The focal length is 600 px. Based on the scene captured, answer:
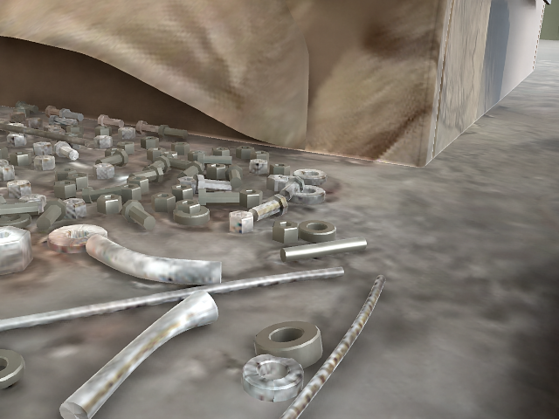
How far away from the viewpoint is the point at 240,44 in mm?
279

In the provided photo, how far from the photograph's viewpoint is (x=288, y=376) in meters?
0.114

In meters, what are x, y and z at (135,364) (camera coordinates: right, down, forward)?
(-0.028, 0.030, 0.115)

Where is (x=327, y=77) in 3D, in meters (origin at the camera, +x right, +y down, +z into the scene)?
(0.022, -0.061, 0.276)

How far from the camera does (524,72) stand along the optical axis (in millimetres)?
597

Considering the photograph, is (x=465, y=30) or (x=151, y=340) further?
(x=465, y=30)

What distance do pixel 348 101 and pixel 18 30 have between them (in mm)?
187

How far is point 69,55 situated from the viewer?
0.340 m

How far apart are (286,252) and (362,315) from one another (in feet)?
0.123

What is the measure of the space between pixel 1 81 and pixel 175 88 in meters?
0.149

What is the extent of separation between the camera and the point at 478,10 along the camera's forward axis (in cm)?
32.6

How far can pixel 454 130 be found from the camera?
32.1cm

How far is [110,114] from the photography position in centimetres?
34.0

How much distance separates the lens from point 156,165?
0.780ft

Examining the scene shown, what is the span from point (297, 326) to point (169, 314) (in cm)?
2.8

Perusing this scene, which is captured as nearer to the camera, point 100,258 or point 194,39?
point 100,258

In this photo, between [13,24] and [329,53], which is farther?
[13,24]
